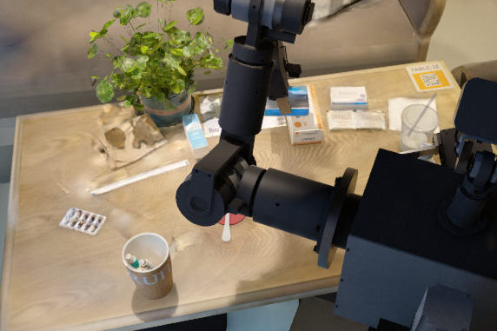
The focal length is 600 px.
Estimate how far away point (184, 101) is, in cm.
146.4
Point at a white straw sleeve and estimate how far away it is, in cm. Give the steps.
Position in the image: (161, 168)
Edge pixels: (90, 192), (188, 159)
Size in the image = √((188 - 90)² + (192 - 159)²) = 103 px
Actual size ≈ 24.0 cm
Distance = focal length · actual size / size in the image = 600 · 24.0 / 103 = 139.8 cm
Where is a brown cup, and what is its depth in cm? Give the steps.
Position in the image: (157, 276)
Edge pixels: (130, 276), (170, 256)
Size in the image = √((170 - 130)² + (276 - 256)²) = 45 px
Actual size ≈ 8.4 cm
Distance = focal length · actual size / size in the image = 600 · 8.4 / 45 = 112.0 cm
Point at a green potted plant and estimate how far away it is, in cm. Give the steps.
Position in the image: (158, 77)
Edge pixels: (142, 110), (175, 20)
Size in the image = √((175 - 142)² + (110 - 20)²) = 96 px
Actual size ≈ 22.7 cm
Distance = focal length · actual size / size in the image = 600 · 22.7 / 96 = 141.9 cm
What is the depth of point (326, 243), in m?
0.890
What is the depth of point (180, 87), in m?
1.398
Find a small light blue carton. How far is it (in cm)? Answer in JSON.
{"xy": [200, 138], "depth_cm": 144.8}
